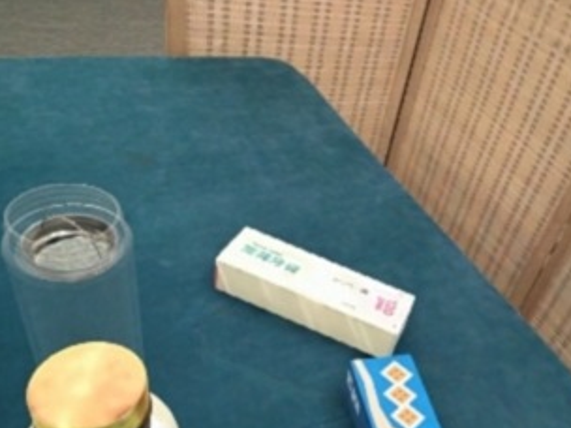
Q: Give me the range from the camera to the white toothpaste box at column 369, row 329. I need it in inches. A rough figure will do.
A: 20 in
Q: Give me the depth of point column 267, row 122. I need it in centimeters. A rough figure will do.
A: 85 cm
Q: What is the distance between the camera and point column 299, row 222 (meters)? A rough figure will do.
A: 0.67 m
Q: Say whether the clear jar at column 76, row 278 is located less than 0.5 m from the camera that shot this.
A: yep
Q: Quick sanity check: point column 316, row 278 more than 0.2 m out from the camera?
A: yep
